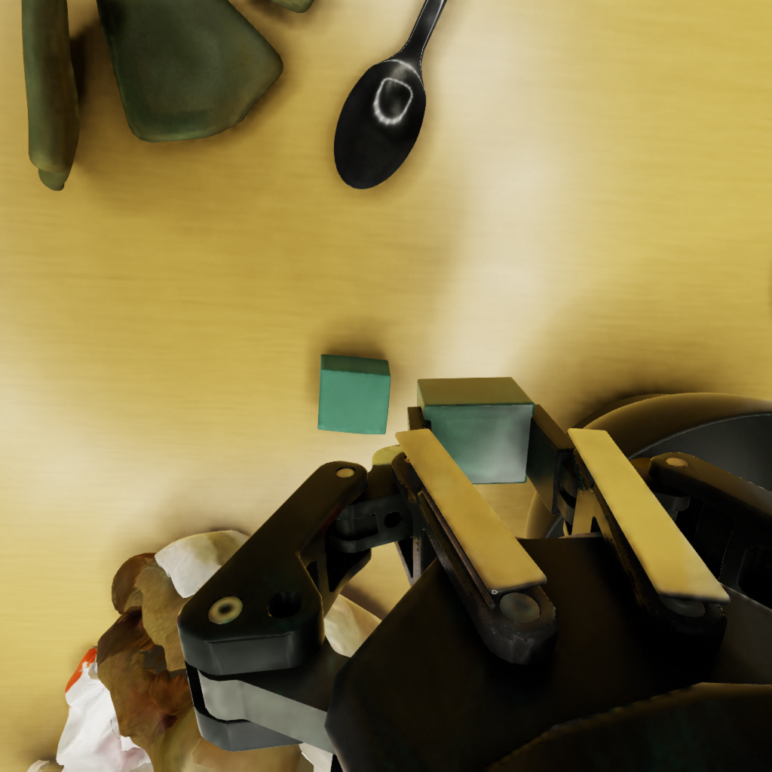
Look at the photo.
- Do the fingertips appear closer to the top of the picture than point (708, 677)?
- Yes.
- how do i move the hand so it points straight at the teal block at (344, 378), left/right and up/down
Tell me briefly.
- 2.0 inches left and 0.1 inches up, roughly.
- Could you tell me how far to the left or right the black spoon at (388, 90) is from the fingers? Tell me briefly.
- 1.1 inches left to line up with the black spoon at (388, 90).
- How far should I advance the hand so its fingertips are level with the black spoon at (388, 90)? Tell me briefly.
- That'd be 2.5 inches.
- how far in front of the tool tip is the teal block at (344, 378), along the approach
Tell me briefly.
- About 2.1 inches, forward only.
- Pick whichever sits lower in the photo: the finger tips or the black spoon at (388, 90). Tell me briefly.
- The finger tips are lower in the photo.
